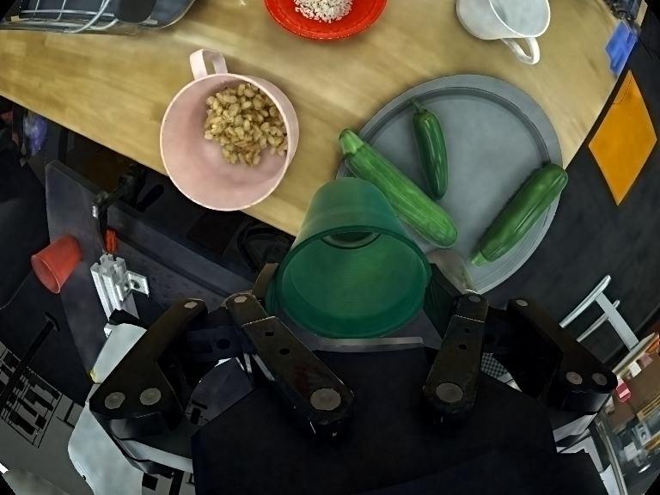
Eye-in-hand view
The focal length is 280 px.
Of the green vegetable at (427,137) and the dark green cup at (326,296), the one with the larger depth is the green vegetable.
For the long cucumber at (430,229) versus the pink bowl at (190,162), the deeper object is the long cucumber.
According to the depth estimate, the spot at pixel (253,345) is six centimetres from the camera.
